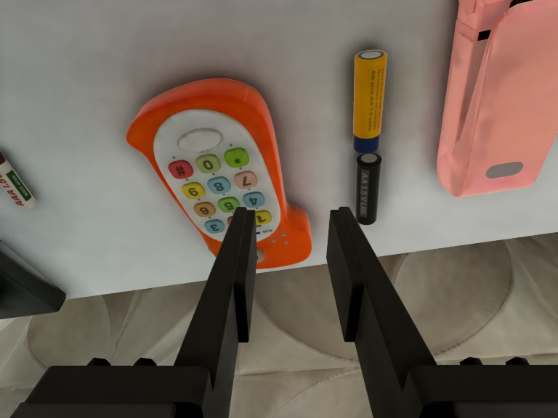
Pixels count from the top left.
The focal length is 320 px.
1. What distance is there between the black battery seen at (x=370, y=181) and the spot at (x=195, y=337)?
143 millimetres
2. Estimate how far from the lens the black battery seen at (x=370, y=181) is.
183 millimetres
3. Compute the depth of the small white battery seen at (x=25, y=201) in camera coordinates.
204 millimetres
